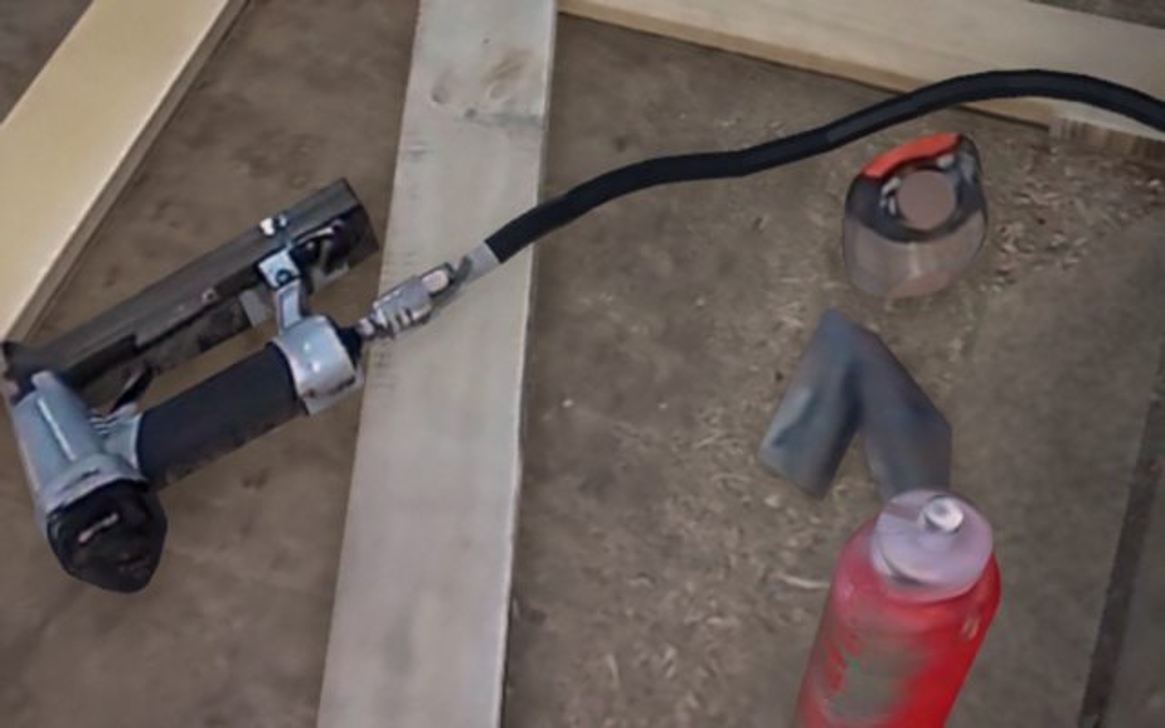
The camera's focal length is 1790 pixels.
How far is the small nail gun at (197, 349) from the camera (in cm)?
89.9
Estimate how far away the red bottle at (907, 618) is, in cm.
67.1
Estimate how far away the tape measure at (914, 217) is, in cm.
91.3
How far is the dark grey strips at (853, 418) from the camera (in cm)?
88.0
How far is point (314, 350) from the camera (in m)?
0.858
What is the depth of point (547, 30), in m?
1.022
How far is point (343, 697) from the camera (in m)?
0.790
